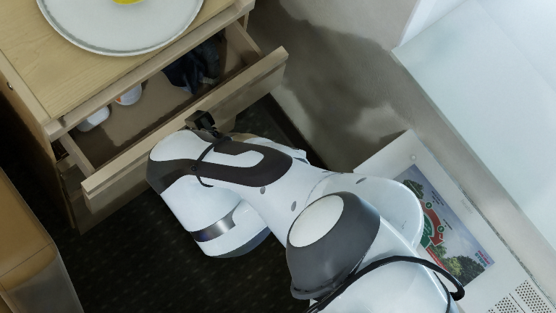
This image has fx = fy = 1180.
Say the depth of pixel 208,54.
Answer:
1.9 metres
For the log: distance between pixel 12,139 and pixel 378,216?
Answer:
1.3 metres
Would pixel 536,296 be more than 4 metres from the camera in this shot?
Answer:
no
